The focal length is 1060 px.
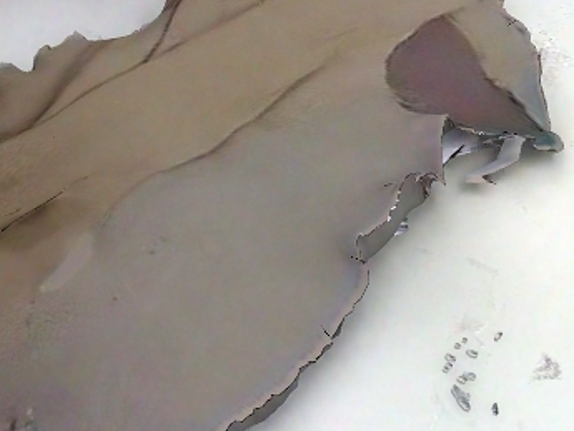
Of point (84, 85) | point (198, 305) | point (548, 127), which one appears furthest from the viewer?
point (548, 127)

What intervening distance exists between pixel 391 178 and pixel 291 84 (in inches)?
4.23

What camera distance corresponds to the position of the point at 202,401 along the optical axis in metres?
0.593

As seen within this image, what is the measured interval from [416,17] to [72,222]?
1.035 feet

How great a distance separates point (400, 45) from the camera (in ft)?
2.622

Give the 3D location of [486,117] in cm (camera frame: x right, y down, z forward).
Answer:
(14.3, -7.1, 77.3)

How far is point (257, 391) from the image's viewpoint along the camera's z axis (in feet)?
2.000

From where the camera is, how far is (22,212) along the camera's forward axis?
0.680 metres

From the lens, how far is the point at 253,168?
71.0 cm

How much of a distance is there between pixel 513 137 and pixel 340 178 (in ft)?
0.457

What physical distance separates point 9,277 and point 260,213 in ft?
0.538

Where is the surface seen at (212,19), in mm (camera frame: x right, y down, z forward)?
(-56, -147, 785)

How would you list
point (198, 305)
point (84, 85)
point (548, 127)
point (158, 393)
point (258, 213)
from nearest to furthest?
point (158, 393) → point (198, 305) → point (258, 213) → point (84, 85) → point (548, 127)

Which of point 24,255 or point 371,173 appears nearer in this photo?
point 24,255

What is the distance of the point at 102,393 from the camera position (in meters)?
0.588

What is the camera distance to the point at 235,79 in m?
0.761

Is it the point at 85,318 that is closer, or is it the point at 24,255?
the point at 85,318

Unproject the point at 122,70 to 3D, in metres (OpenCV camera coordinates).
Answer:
(-0.117, -0.103, 0.748)

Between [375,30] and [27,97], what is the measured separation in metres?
0.265

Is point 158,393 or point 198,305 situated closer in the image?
point 158,393

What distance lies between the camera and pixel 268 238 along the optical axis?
670 mm

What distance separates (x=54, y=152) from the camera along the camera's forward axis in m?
0.707

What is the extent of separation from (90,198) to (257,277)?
0.401 ft
